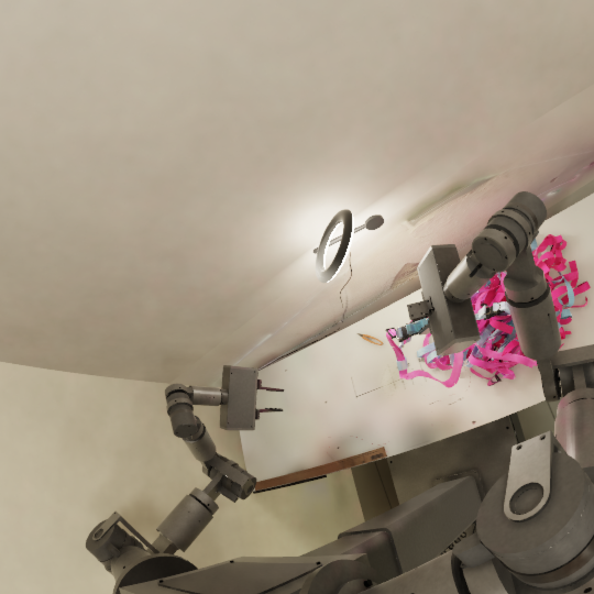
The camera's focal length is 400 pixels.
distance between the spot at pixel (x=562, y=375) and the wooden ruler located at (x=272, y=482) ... 114.6 centimeters
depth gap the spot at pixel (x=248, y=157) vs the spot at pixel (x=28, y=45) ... 29.8 centimeters
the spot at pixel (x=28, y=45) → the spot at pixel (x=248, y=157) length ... 42.4 centimeters
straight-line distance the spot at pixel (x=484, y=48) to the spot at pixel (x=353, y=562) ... 83.4 centimeters
